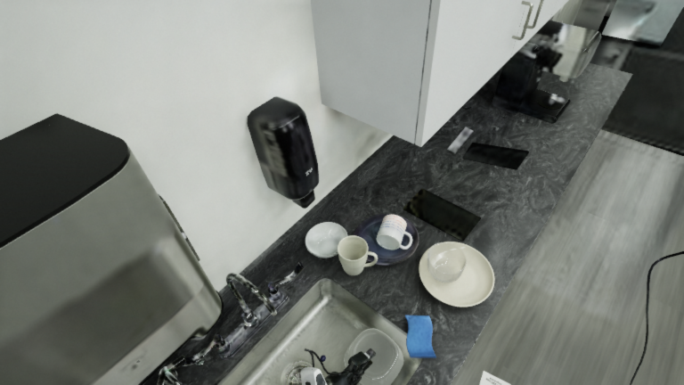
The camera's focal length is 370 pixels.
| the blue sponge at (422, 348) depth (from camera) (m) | 1.01 |
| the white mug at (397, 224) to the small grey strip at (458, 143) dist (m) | 0.58 |
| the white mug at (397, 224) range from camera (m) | 1.23 |
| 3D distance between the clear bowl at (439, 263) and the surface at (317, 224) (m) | 0.43 |
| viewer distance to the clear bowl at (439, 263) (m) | 1.20 |
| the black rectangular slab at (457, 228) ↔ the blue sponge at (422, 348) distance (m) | 0.45 |
